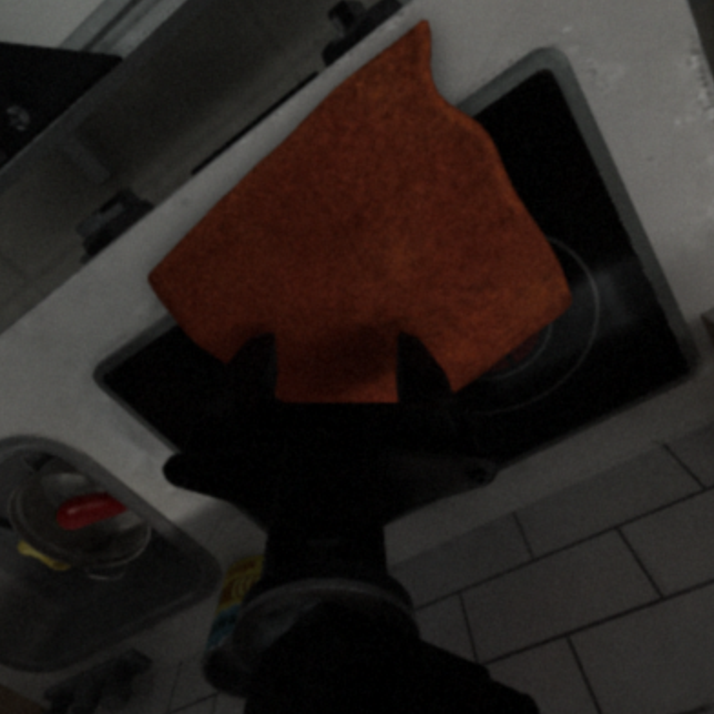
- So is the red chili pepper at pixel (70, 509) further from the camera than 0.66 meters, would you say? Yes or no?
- No.
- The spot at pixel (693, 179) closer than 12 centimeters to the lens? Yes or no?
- No.
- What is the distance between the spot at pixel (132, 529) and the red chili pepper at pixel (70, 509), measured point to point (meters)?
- approx 0.057 meters
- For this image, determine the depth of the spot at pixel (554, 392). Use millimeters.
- The spot at pixel (554, 392) sits about 242 millimeters away.
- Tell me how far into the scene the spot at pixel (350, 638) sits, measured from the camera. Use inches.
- It's 3.5 inches away.
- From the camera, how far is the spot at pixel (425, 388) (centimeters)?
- 15.2 centimeters, roughly.
